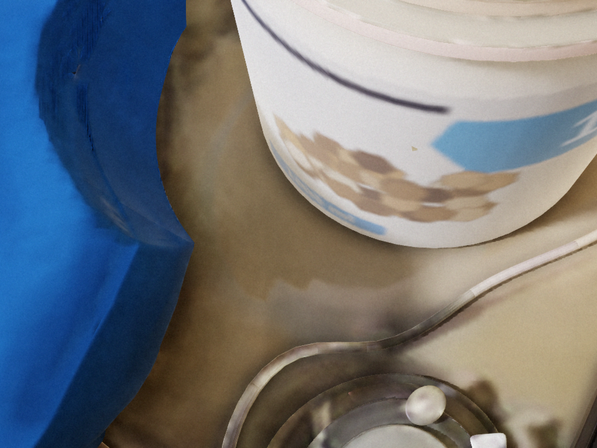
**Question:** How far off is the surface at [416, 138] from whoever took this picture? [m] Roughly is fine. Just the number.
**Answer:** 0.18

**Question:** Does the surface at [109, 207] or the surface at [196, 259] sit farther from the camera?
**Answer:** surface at [196, 259]

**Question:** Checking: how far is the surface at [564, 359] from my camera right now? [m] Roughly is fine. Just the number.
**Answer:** 0.24

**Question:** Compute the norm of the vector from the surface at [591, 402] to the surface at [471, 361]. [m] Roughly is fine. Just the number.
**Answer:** 0.04

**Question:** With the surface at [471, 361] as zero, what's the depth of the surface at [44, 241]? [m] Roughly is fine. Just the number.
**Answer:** -0.08

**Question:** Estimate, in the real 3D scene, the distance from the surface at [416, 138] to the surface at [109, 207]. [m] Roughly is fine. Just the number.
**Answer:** 0.07

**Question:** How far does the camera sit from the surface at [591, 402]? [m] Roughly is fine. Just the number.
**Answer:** 0.24

